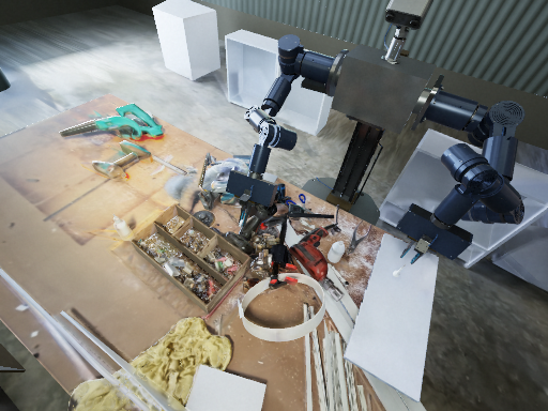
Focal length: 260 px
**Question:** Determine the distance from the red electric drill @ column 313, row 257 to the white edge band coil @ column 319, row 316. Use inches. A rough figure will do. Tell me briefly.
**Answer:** Roughly 9 inches in a straight line.

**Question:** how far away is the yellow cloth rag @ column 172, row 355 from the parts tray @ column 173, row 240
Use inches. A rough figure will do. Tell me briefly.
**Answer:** Just about 14 inches.

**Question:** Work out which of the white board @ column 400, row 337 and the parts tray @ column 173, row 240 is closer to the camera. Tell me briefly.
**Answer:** Should be the white board.

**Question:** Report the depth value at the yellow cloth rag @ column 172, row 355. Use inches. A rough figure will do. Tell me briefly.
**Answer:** Estimated at 28 inches.

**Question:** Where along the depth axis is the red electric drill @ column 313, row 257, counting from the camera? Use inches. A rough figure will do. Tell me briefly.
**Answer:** 36 inches from the camera.

